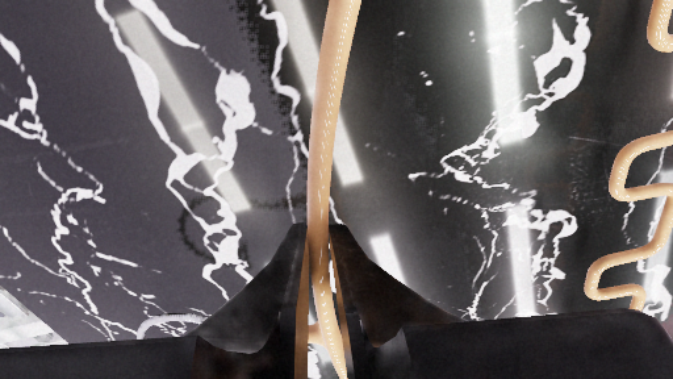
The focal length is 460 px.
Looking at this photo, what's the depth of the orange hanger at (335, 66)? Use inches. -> It's 3.9 in away.
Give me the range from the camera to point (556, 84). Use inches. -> It's roughly 6.0 in from the lens.
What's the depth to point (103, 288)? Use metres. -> Somewhere near 0.211 m.
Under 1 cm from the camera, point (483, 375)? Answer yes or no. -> no
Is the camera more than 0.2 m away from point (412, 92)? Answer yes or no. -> no
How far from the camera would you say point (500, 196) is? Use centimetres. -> 18.1 cm or so.
